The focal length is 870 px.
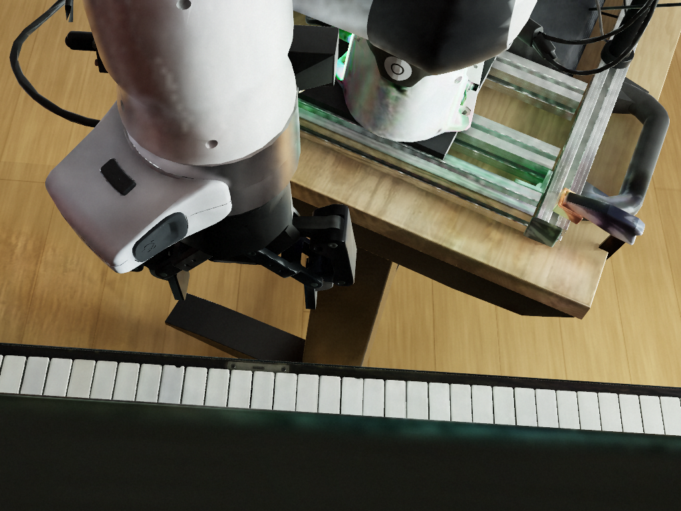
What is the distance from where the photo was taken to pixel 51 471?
30.1 cm

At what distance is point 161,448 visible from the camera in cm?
30.9

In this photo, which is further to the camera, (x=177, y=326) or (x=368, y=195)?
(x=177, y=326)

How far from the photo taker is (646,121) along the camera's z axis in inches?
45.02

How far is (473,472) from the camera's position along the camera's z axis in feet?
1.04

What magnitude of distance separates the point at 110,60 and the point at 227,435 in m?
0.16

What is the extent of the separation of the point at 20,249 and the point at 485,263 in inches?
45.65

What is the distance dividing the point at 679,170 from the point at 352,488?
2027 millimetres

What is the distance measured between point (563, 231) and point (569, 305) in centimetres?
8.9

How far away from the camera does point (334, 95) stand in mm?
1083

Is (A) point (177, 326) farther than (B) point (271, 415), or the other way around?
(A) point (177, 326)

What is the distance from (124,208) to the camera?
1.372ft

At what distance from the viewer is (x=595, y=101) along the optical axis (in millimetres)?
1134

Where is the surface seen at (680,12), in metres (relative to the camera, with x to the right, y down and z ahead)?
(0.508, -0.362, 1.297)

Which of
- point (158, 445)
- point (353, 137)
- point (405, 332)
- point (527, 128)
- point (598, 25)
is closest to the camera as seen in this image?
point (158, 445)

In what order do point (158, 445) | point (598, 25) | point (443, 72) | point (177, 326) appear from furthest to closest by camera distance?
1. point (177, 326)
2. point (598, 25)
3. point (443, 72)
4. point (158, 445)

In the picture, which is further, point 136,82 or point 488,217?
point 488,217

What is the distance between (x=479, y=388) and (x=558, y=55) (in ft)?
1.58

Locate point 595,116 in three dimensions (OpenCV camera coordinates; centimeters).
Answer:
(33.3, -18.1, 113.6)

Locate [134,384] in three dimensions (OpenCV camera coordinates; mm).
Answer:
(-215, 134, 906)

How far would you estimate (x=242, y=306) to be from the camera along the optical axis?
181.3 cm

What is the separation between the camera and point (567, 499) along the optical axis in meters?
0.32

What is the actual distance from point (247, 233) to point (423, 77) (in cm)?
55.3
